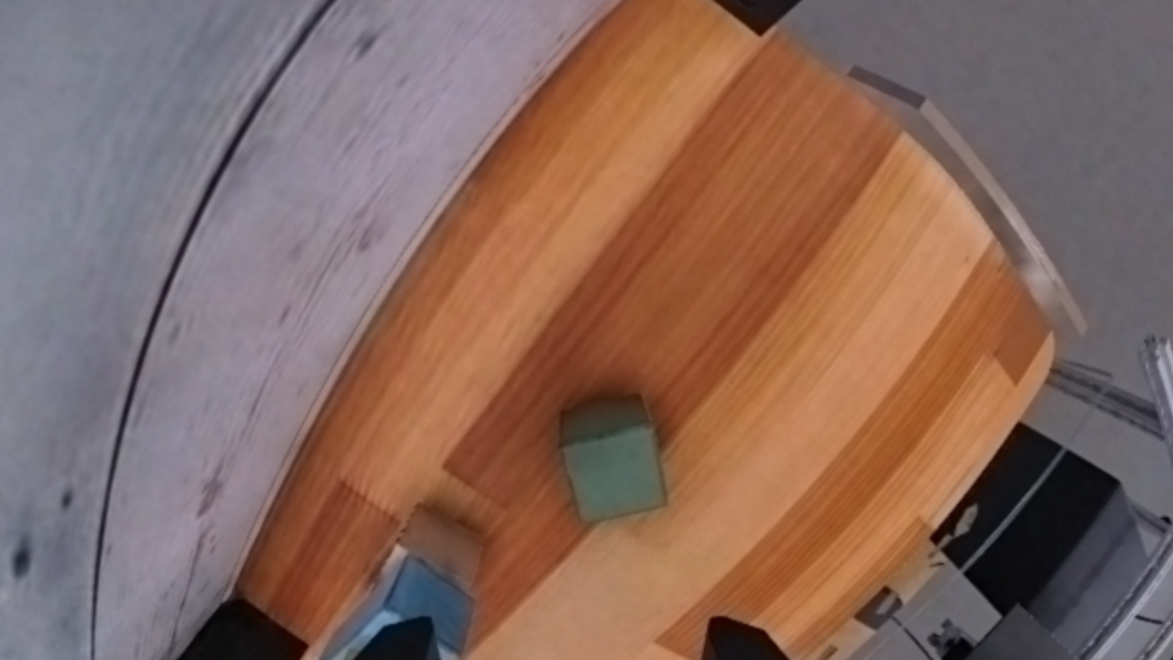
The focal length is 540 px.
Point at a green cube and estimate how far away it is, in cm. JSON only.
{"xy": [622, 484], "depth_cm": 15.8}
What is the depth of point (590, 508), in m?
0.160
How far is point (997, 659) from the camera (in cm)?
20.5
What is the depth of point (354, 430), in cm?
18.7
